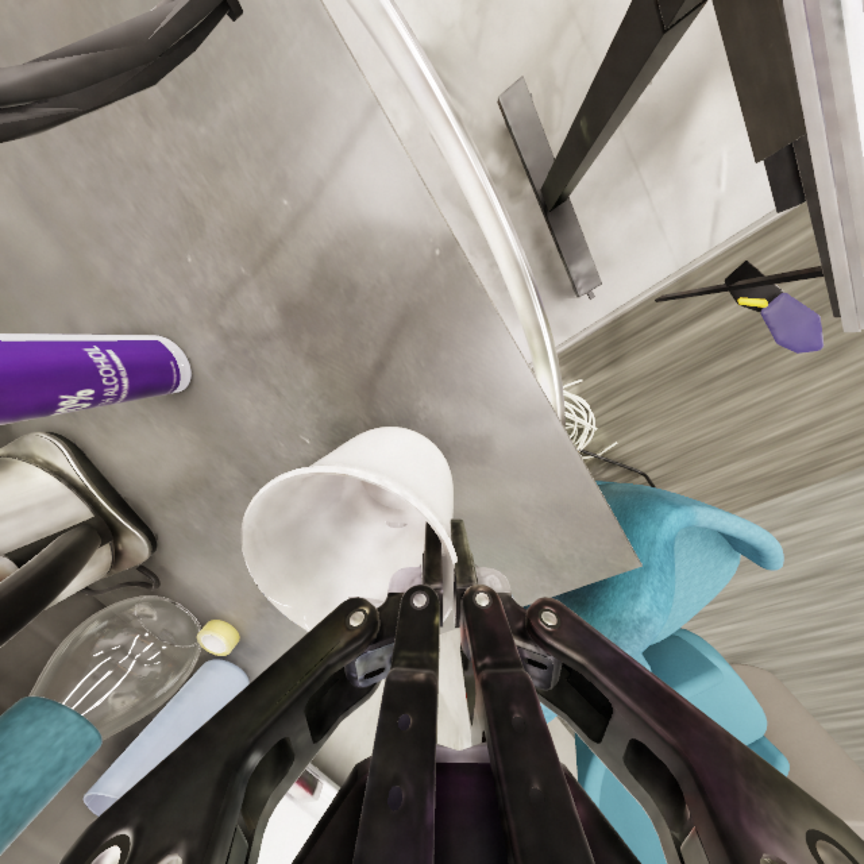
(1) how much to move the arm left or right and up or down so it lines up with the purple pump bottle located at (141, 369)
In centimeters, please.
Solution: Move 21.3 centimeters left and 7.0 centimeters up to align with the purple pump bottle.
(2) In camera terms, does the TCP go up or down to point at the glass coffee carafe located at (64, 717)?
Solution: That's a move down.
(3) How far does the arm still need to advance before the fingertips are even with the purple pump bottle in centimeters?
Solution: Something like 8.7 centimeters.
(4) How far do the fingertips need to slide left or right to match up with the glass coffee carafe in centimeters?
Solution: About 33.8 centimeters left, I think.
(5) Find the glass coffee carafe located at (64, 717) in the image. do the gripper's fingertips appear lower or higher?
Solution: In the image, the gripper's fingertips appear higher than the glass coffee carafe located at (64, 717).
